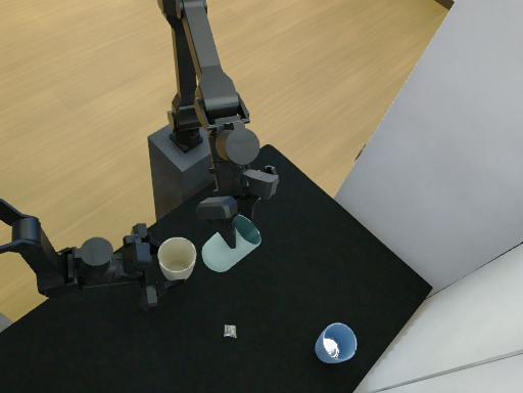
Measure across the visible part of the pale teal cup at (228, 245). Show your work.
Physical size ≈ 11.8 cm
Opposite edges: (206, 264), (254, 225)
Apparent size = sqrt((254 - 206)^2 + (264 - 225)^2) = 62 px
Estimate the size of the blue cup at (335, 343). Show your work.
Physical size ≈ 8.9 cm
Opposite edges: (315, 343), (356, 343)
Apparent size = 356 - 315 = 41 px
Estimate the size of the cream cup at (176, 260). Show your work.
Physical size ≈ 8.7 cm
Opposite edges: (176, 237), (176, 279)
Apparent size = 279 - 237 = 42 px
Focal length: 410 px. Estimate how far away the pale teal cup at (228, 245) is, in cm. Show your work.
Distance = focal length * physical size / apparent size = 410 * 11.8 / 62 = 78.0 cm
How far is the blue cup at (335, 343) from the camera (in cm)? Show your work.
Distance = focal length * physical size / apparent size = 410 * 8.9 / 41 = 89.0 cm
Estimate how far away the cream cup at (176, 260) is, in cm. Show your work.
Distance = focal length * physical size / apparent size = 410 * 8.7 / 42 = 84.9 cm
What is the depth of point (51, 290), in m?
0.766
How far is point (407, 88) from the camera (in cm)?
84.9
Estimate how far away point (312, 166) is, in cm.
215.2
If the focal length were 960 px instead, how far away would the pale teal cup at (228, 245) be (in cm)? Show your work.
Distance = focal length * physical size / apparent size = 960 * 11.8 / 62 = 182.7 cm
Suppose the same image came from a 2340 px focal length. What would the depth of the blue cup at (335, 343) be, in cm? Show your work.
Distance = focal length * physical size / apparent size = 2340 * 8.9 / 41 = 508.0 cm
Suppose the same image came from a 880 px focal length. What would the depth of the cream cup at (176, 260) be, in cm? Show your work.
Distance = focal length * physical size / apparent size = 880 * 8.7 / 42 = 182.3 cm
